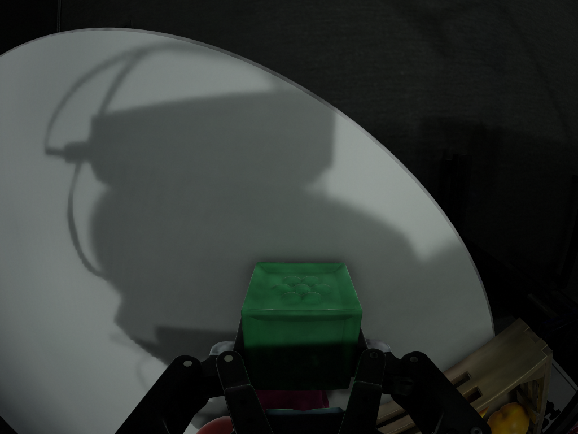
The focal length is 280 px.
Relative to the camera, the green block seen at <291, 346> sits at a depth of 12.6 centimeters.
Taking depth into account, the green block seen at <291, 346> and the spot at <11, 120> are 26.3 centimeters apart.
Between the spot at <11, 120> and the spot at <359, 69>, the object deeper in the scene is the spot at <359, 69>.
